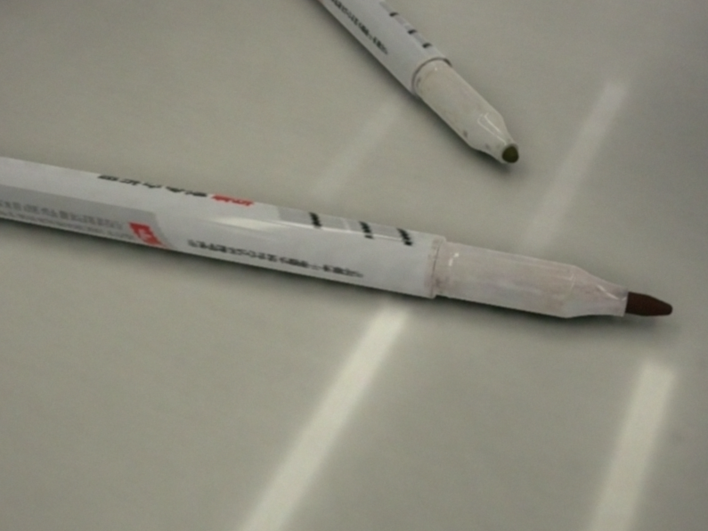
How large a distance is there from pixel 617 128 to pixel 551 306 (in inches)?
2.17

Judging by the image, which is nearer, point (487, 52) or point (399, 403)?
point (399, 403)

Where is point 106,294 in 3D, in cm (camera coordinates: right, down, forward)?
(-4.2, 0.5, 13.4)

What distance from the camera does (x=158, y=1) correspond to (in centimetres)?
20.8

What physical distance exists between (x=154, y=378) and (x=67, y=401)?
1.3cm

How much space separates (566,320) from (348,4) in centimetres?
9.7

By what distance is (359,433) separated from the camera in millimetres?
111

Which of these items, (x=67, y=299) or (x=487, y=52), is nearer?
(x=67, y=299)

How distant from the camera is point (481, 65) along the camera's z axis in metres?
0.17

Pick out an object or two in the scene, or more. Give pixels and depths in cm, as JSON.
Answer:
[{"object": "pen", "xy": [103, 208], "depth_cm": 13.6}]

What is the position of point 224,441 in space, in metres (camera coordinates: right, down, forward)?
(-0.018, 0.025, 0.111)

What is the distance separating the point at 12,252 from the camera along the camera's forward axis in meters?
0.14

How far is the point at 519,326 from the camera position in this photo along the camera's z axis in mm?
122

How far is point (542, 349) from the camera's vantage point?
0.12m

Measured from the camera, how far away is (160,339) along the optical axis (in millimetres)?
126

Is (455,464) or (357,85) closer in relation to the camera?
(455,464)

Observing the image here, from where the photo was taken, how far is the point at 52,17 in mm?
206

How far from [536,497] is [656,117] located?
90 mm
